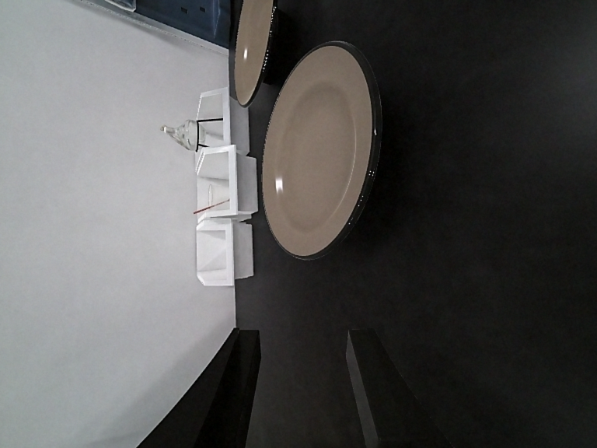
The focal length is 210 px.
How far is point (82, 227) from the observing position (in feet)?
1.801

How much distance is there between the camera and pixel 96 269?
0.555 meters

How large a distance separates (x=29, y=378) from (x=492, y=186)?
895 mm

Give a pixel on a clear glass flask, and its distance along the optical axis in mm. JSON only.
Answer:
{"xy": [190, 128], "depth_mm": 567}

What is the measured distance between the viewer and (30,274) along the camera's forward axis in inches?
19.54

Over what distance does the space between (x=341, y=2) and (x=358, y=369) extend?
0.378 meters

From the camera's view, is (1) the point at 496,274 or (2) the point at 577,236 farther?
(1) the point at 496,274

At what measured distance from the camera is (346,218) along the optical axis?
181 mm

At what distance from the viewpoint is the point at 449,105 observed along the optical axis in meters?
0.161

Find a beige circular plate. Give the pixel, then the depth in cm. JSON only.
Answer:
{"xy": [319, 112], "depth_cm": 25.2}

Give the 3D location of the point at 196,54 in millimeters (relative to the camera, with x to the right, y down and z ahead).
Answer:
(-354, -589, 735)

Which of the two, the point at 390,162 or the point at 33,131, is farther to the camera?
the point at 33,131

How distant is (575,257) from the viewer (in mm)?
111

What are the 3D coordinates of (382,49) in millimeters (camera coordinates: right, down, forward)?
(84, -174, 212)

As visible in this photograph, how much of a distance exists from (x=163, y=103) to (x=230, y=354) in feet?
2.714

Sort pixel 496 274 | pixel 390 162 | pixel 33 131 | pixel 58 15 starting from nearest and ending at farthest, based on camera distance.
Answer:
pixel 496 274
pixel 390 162
pixel 33 131
pixel 58 15

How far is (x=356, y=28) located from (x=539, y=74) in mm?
196

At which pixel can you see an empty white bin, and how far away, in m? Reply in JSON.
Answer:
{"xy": [221, 254], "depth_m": 0.708}

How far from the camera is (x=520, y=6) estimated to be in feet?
0.419

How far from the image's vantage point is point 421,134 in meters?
0.179
